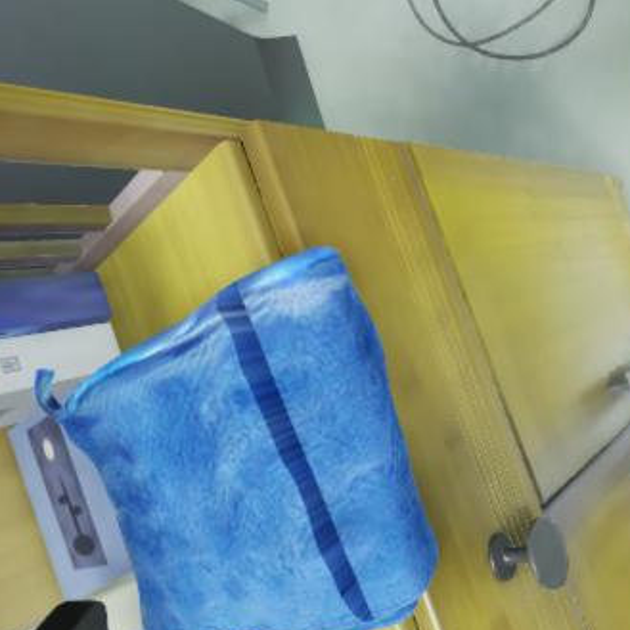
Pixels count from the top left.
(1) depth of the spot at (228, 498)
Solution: Estimated at 28 cm.
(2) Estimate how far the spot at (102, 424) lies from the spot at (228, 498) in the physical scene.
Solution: Somewhere around 9 cm.
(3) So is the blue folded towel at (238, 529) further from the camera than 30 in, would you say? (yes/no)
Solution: no
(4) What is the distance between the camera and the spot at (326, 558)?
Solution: 25 cm from the camera.
